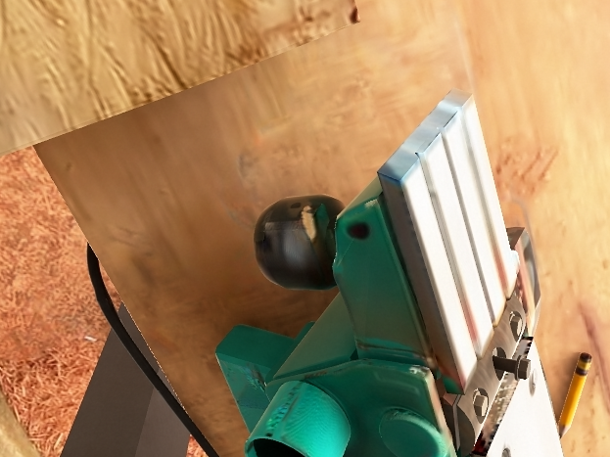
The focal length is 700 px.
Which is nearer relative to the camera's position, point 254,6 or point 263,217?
point 254,6

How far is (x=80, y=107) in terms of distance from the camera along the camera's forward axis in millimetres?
287

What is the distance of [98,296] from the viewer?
0.406m

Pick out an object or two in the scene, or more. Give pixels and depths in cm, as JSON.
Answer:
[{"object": "black screw", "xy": [519, 364], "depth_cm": 29.8}, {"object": "yellow pencil", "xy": [564, 424], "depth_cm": 43.6}]

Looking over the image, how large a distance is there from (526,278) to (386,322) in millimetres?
115

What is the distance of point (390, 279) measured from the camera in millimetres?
258

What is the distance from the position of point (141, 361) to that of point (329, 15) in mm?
242

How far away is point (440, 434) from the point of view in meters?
0.275

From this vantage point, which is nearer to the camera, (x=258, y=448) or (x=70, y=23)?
(x=70, y=23)

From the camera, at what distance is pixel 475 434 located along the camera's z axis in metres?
0.280

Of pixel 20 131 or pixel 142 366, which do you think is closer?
pixel 20 131

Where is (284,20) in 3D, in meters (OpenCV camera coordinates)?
(-0.008, -0.080, 0.271)

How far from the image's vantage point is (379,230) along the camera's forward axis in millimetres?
248

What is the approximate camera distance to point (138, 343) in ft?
3.476

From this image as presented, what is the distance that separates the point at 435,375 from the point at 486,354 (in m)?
0.038

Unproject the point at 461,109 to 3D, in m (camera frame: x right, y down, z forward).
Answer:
(0.062, -0.047, 0.279)

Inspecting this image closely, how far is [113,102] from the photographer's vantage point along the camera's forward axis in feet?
0.939
